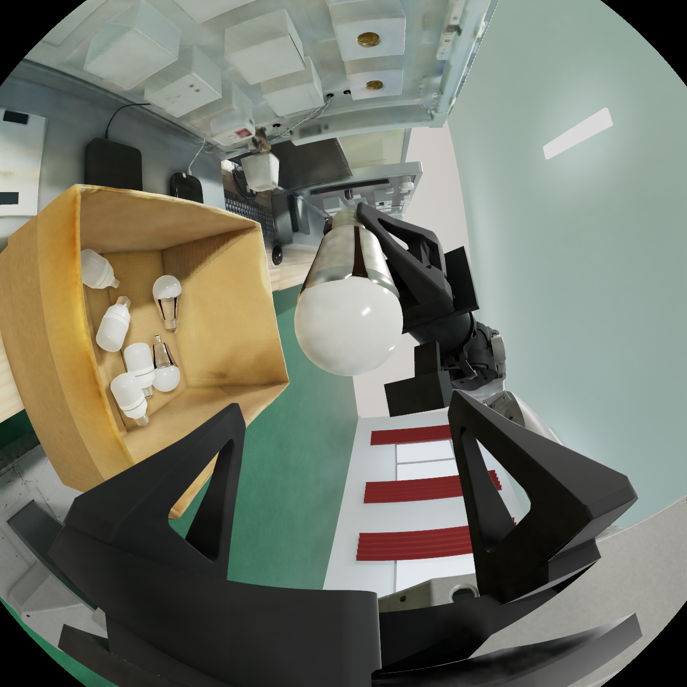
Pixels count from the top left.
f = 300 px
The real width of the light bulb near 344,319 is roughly 0.055m.
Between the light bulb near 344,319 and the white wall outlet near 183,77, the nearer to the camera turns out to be the light bulb.
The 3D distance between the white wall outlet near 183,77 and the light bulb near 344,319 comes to 0.410m.
